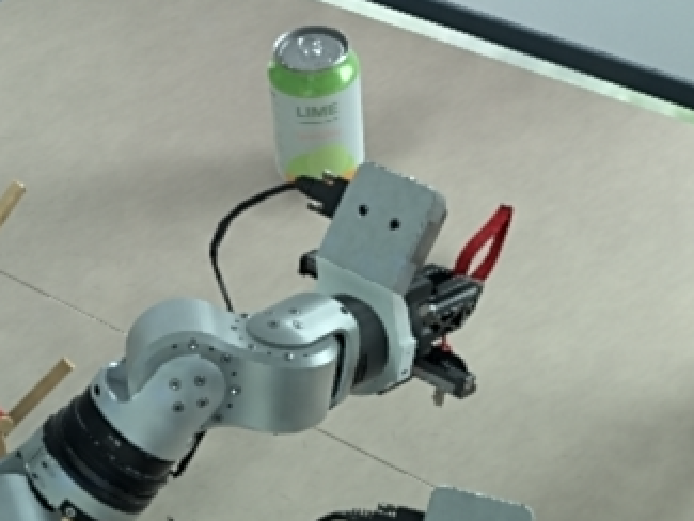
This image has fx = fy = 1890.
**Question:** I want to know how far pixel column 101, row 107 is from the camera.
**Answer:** 5.0 feet.

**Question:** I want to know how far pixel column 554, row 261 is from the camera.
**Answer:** 4.4 feet.

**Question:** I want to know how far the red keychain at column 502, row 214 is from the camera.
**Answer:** 3.5 feet.

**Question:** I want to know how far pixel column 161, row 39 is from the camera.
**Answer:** 5.2 feet.

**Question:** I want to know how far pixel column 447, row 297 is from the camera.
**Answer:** 3.4 feet.

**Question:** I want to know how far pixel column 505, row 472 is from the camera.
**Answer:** 4.0 feet.

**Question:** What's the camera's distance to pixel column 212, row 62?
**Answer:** 5.1 feet.

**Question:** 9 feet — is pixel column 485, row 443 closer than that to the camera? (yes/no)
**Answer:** Yes.

